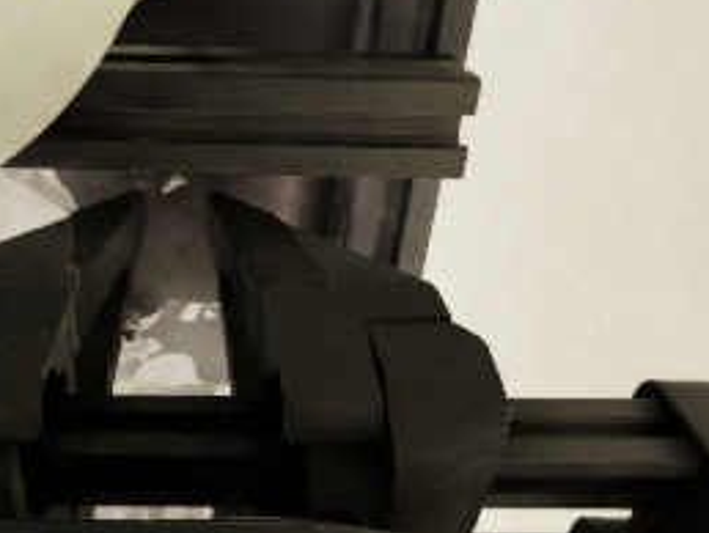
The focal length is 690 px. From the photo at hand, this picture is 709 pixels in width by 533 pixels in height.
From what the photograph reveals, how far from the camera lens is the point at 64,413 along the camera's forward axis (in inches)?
3.34

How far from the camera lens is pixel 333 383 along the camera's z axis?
8.4 cm

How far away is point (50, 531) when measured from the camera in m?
0.052

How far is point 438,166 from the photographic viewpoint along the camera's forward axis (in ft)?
0.441

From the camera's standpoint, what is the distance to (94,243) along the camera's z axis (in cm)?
11.0

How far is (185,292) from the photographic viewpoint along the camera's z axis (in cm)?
18.8

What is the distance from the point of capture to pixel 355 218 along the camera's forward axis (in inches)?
6.37

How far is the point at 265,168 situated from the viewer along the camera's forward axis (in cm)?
12.8

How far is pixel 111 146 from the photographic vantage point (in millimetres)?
120
